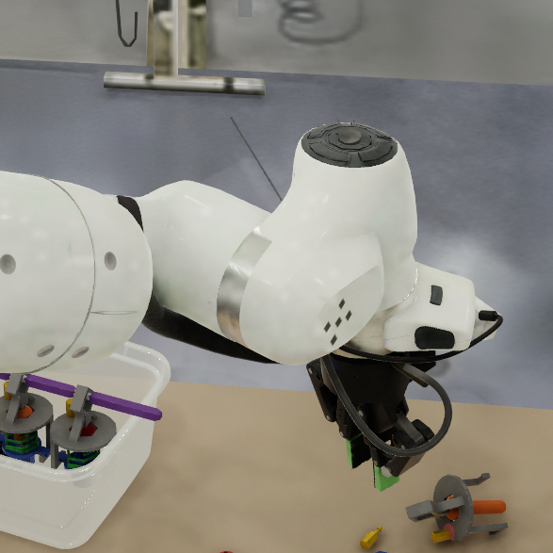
estimated depth of the rod at column 143, row 411 (meters):
1.3
Distance (the rod at column 143, row 411, the spot at column 445, row 379) (meters):
1.8
the spot at column 211, row 372 depth from viewpoint (meters):
3.0
the spot at column 68, row 403 distance to camera (meters):
1.3
estimated depth of the spot at column 445, row 379 (meters):
3.0
Euclidean distance the spot at column 156, row 516 to the spot at column 28, row 382 (meters):
0.2
